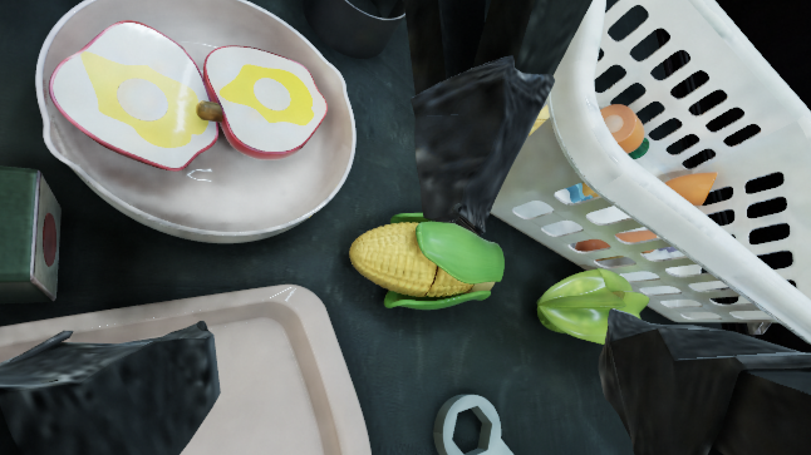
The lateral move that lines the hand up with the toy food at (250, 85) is 8.2 centimetres left.
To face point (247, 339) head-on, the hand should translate 8.1 centimetres left and 6.7 centimetres down.
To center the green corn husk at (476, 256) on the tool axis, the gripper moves 2.2 centimetres right and 4.5 centimetres down.
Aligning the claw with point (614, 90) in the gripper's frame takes 14.3 centimetres right and 2.9 centimetres up.
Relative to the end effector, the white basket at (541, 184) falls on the right.
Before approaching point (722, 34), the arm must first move 19.9 centimetres right and 6.7 centimetres up.
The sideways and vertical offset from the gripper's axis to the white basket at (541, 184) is 5.8 centimetres right and 1.4 centimetres down.
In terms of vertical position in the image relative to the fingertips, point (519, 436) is further down.
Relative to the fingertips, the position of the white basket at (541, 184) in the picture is higher.
